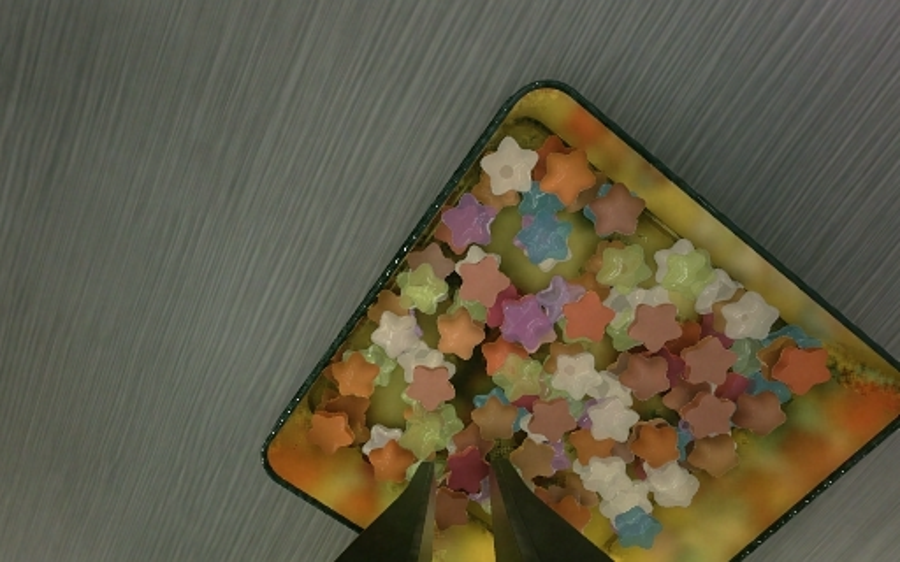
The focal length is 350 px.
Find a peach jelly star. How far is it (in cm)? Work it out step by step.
Pixel: (491, 413)
Endpoints: (474, 410), (513, 429)
Apparent span = √((513 - 474)² + (429 - 410)²) = 43 px
True span ≈ 1.8 cm
Distance = focal length × true span / apparent span = 350 × 1.8 / 43 = 14.7 cm
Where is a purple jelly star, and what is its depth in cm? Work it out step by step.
Pixel: (466, 216)
Endpoints: (455, 247), (480, 203)
Apparent span = √((480 - 455)² + (247 - 203)²) = 51 px
True span ≈ 1.8 cm
Distance = focal length × true span / apparent span = 350 × 1.8 / 51 = 12.4 cm
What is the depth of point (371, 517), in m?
0.146
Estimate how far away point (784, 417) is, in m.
0.145
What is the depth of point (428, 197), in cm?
15.0
